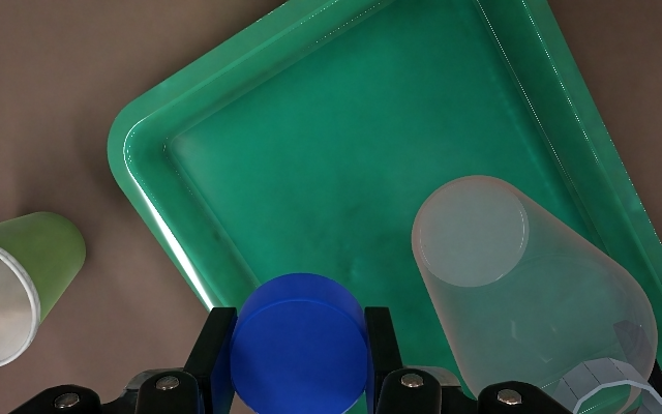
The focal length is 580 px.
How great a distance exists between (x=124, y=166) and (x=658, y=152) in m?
0.330

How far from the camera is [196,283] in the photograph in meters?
0.358

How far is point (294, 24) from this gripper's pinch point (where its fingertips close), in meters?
0.206

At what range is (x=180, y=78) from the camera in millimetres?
326

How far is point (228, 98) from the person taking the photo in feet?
1.176

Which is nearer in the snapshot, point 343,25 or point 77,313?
point 343,25

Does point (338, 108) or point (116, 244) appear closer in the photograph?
point (338, 108)

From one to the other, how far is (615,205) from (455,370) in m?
0.154

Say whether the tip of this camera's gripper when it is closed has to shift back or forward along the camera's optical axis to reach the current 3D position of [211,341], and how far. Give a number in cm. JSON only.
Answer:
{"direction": "back", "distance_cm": 2.4}

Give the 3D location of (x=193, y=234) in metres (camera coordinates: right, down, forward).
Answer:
(-0.085, 0.017, 0.361)

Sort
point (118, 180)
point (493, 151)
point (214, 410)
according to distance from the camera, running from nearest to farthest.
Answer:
point (214, 410) < point (118, 180) < point (493, 151)

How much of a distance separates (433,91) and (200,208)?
165 mm

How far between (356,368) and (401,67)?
0.241 metres

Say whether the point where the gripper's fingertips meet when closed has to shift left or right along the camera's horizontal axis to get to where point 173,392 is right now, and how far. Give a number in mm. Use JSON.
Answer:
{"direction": "left", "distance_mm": 23}

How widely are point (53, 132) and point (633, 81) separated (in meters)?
0.363

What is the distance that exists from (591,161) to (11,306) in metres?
0.362

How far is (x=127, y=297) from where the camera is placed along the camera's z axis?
1.299 feet

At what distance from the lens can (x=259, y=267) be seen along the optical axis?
0.388 m

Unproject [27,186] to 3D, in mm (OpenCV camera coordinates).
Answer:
(-196, -13, 376)

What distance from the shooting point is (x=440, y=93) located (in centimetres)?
35.7

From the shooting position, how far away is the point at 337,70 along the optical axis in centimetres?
35.4

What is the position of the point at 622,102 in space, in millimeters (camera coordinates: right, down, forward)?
(181, -65, 361)

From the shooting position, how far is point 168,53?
35.4cm

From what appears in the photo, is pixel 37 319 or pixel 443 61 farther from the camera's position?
pixel 443 61

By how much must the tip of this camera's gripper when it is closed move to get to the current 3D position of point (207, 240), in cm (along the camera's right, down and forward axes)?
(-7.0, -1.6, 20.3)

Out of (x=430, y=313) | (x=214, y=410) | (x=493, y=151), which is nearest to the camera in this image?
(x=214, y=410)

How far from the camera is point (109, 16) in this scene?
0.349 metres
